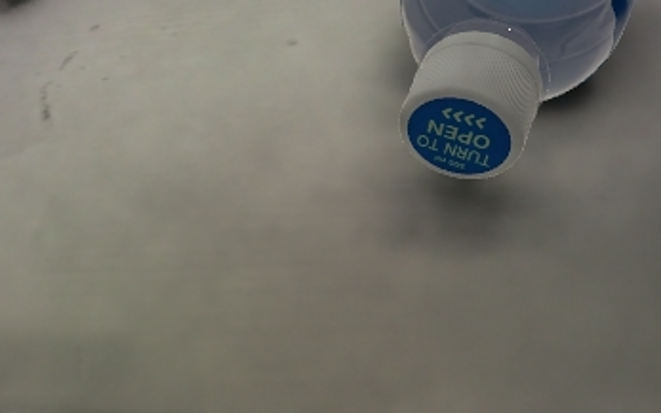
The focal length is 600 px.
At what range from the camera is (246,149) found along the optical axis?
200 millimetres

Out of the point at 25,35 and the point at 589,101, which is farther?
the point at 25,35

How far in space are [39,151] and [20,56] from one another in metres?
0.07

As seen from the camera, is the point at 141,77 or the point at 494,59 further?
the point at 141,77

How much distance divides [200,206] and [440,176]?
0.07 metres

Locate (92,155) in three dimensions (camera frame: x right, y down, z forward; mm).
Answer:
(-84, -18, 209)

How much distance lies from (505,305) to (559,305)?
0.041 ft

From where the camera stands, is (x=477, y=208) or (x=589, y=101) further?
(x=589, y=101)

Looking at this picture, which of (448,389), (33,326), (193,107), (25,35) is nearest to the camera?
(448,389)

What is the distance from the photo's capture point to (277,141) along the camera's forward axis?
0.657 ft

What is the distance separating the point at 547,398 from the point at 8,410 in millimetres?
132

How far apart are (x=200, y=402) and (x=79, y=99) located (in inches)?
5.55

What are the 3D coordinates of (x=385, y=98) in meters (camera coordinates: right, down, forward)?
(0.018, -0.036, 0.207)

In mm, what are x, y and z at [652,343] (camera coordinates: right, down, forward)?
(73, 31, 139)

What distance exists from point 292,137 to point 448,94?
0.07 metres

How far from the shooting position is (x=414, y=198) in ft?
0.58

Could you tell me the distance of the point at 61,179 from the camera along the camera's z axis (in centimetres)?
20.3

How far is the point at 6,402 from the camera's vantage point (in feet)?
0.49

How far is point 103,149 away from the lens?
0.21 meters

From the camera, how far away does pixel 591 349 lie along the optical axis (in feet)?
0.46

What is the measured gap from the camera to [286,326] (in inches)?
6.08

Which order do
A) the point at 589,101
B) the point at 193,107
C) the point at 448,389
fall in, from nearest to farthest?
the point at 448,389 → the point at 589,101 → the point at 193,107

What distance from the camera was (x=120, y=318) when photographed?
0.16 m
